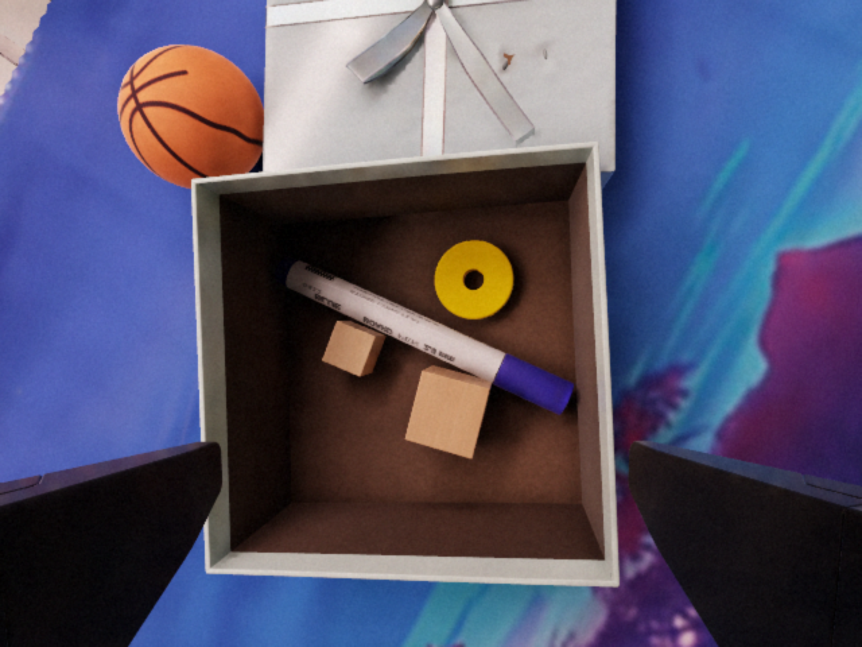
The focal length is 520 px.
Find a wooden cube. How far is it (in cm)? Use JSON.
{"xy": [356, 341], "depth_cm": 23.2}
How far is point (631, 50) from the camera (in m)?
0.24
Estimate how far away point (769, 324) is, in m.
0.23
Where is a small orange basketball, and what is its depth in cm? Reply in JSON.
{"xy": [185, 117], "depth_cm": 20.8}
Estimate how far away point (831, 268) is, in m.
0.22
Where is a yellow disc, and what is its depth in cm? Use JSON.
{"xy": [451, 264], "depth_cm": 23.9}
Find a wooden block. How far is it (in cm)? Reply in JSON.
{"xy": [454, 432], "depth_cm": 21.5}
